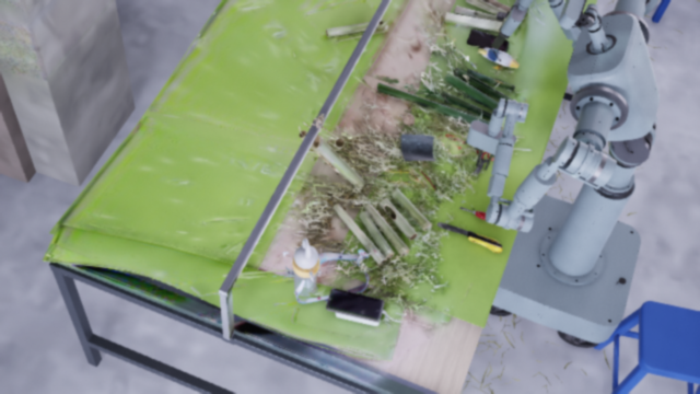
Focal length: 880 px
- Could you estimate how far the metal rail at 261,224 is from the camera, in meters?
- 2.60 m
- Judging from the image, how far is the black rectangular slab at 373,304 from the metal rail at 261,224, in meters?
- 0.44 m
- Find which of the spot at 466,109 and the black rectangular slab at 373,304 lies farther from the camera.
- The spot at 466,109
- Which one is less deep in the scene, the spot at 117,69 or the spot at 399,317?
- The spot at 399,317
- Is the spot at 173,284 nearer to the camera than the spot at 411,117, or the other way round?
- The spot at 173,284
- Estimate the distance that separates the dark grey sheet at 413,149 and the thick green bamboo tube at 469,91. Report lengths in meters.
- 0.36 m
- Tell me if the dark grey sheet at 413,149 is nearer to the camera than 2 m. Write 1 for yes and 0 for no.
- 0
- how far the spot at 411,117 from the spot at 173,284
Report lengths in meters.
- 1.06 m
